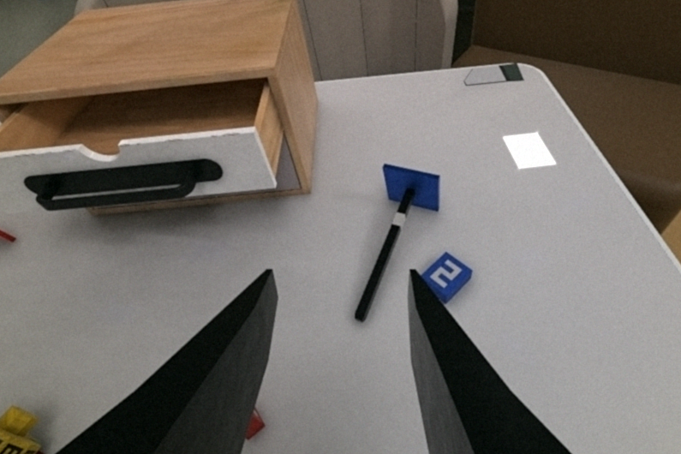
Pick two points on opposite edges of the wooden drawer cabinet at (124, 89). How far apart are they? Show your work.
Real size ≈ 32.0 cm
Edge pixels: (116, 7), (137, 210)
Size in the image = √((137 - 116)² + (210 - 7)²) = 204 px
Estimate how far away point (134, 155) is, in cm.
37.9
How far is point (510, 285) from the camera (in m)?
0.443
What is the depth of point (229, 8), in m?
0.555
